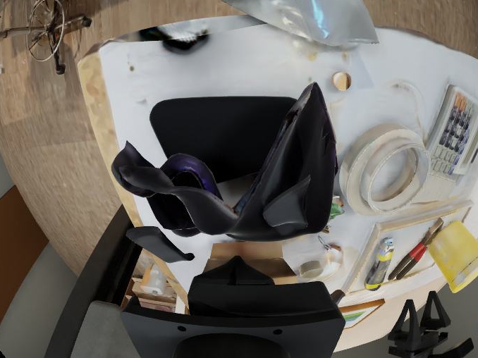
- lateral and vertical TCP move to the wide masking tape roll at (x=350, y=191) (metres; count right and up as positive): 0.114, 0.053
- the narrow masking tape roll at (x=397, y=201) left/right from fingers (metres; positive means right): 0.182
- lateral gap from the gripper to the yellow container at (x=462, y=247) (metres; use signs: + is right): 0.380
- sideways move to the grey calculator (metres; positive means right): 0.278
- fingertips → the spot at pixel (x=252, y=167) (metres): 0.083
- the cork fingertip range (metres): 0.181
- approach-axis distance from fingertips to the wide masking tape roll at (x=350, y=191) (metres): 0.033
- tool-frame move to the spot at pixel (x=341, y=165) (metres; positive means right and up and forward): 0.108, 0.077, 0.047
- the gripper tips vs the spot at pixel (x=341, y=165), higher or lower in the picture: lower
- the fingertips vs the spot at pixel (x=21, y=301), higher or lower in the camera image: higher
